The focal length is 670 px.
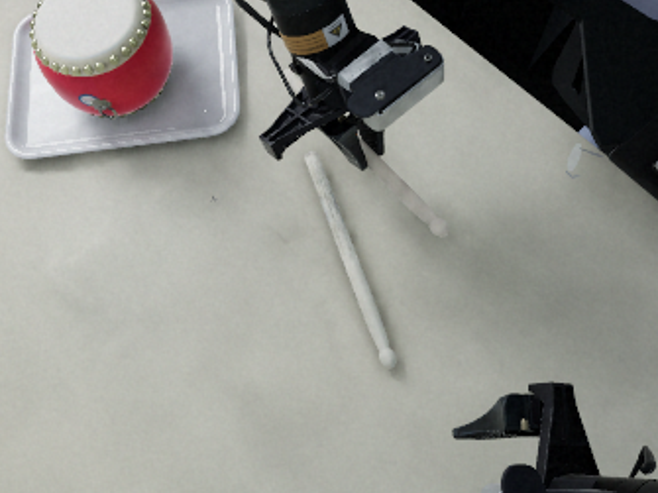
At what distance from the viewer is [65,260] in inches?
26.15

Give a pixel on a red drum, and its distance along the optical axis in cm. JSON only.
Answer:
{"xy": [110, 20], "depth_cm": 62.1}

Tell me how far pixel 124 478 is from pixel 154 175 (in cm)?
29.7

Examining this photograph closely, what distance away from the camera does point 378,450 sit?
1.964ft

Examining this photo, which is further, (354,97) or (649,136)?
(649,136)

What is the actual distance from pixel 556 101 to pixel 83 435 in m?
0.688

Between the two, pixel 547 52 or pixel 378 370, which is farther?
pixel 547 52

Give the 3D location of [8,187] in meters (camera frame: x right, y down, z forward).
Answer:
(-0.346, -0.063, 0.693)

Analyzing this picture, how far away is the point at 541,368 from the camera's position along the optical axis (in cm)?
61.6

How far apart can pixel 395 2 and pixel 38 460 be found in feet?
1.966

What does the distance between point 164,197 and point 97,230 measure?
0.077 meters

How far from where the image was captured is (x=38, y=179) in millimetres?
694

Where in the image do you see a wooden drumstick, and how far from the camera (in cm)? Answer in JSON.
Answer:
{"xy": [415, 199], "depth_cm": 60.5}

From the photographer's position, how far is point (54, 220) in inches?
26.71

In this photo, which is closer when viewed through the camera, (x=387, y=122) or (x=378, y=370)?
(x=387, y=122)

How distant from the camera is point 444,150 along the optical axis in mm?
686

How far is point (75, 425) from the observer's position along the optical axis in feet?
2.012

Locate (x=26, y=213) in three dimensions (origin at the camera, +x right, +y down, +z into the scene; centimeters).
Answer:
(-32.0, -3.5, 68.2)

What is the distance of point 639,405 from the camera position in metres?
0.604
